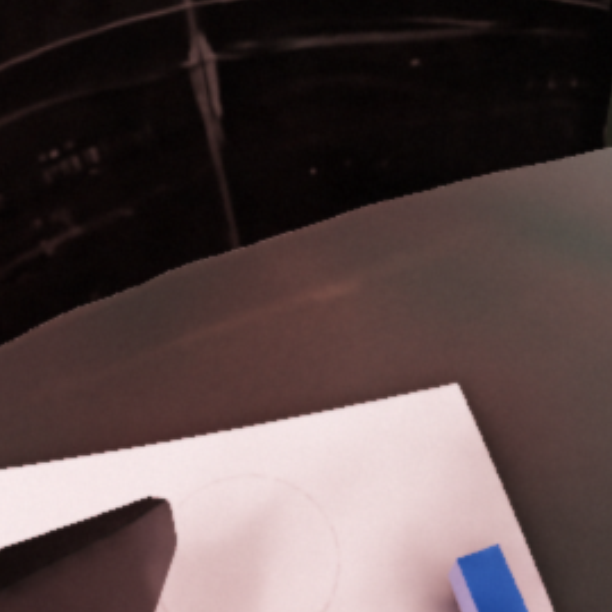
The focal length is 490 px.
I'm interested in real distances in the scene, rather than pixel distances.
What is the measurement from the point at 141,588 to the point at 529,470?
0.139 metres

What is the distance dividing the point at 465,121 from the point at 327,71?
0.925 feet

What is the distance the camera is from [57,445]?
7.38 inches

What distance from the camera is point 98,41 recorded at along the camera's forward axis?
536 millimetres

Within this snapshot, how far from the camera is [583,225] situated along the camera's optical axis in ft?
0.843

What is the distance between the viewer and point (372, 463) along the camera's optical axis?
0.523 feet

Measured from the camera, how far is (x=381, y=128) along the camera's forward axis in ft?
2.546

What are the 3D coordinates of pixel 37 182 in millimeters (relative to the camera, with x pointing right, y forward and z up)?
(-365, 587, 170)

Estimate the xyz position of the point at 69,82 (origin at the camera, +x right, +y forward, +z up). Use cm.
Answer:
(-30.9, 54.0, 28.6)

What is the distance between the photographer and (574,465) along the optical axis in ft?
0.501

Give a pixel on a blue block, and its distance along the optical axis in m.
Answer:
[472, 588], 0.101 m

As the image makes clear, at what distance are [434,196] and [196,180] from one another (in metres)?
0.530

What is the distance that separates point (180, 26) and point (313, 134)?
0.889 ft

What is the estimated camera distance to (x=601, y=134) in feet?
2.862

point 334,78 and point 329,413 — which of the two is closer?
point 329,413

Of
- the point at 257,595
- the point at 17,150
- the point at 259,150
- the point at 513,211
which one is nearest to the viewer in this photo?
the point at 257,595

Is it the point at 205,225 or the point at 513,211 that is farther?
the point at 205,225

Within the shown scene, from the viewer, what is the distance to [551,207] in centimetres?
26.9
